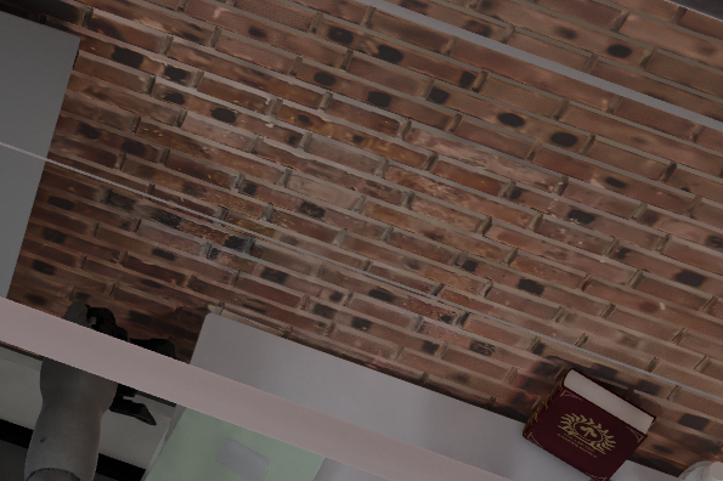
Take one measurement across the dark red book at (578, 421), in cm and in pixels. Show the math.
True size ≈ 16.9 cm
Opposite edges: (544, 400), (632, 453)
Apparent size = sqrt((632 - 544)^2 + (453 - 400)^2) = 103 px
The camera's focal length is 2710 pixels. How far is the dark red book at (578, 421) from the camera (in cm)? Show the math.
Depth = focal length * true size / apparent size = 2710 * 16.9 / 103 = 444.7 cm
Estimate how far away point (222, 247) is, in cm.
446.8
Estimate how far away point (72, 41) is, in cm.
391.6
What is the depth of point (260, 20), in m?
3.882
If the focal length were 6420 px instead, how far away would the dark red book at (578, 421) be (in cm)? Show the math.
Depth = focal length * true size / apparent size = 6420 * 16.9 / 103 = 1053.4 cm
